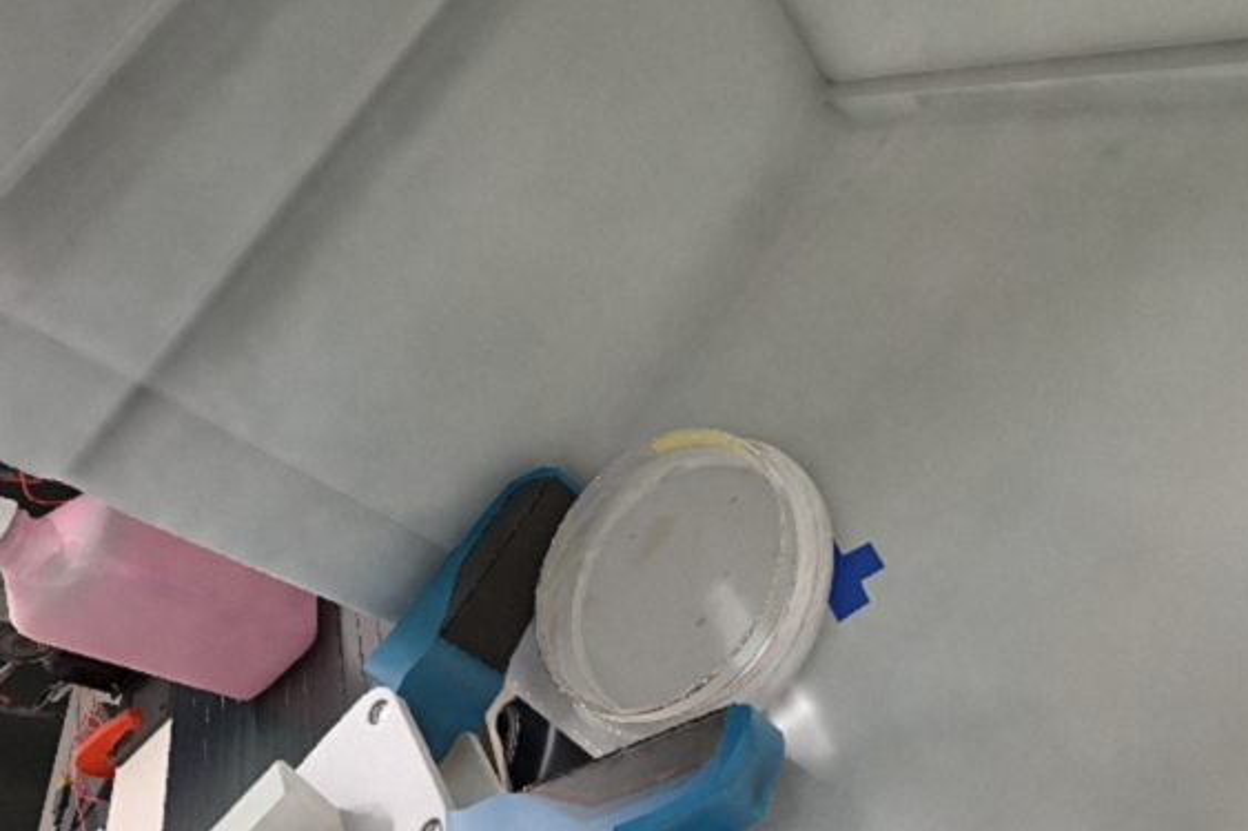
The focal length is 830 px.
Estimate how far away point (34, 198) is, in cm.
19.1
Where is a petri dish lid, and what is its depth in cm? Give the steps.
Position in the image: (708, 517)
Opposite edges: (596, 715), (735, 437)
Apparent size = sqrt((735 - 596)**2 + (715 - 437)**2) = 311 px
Physical size ~ 9.0 cm
Depth = focal length * physical size / apparent size = 830 * 9.0 / 311 = 24.0 cm
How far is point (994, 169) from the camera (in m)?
0.288
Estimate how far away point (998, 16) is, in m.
0.284
